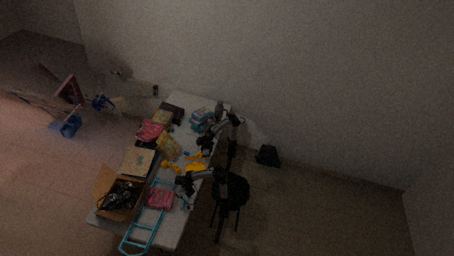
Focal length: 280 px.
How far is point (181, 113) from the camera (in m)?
2.864
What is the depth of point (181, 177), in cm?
208.0
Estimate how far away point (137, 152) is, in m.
2.395
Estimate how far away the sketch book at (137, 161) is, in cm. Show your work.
Physical span ≈ 23.3 cm
Edge pixels: (122, 159), (150, 164)
Span in pixels = √((150 − 122)² + (164 − 159)²) = 28 px
Distance = focal length × physical span / span in pixels = 280 × 23.3 / 28 = 233.0 cm
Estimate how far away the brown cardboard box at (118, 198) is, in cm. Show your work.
Physical span ≈ 35.6 cm
Edge pixels: (93, 187), (139, 207)
Span in pixels = √((139 − 93)² + (207 − 187)²) = 50 px
Distance = focal length × physical span / span in pixels = 280 × 35.6 / 50 = 199.4 cm
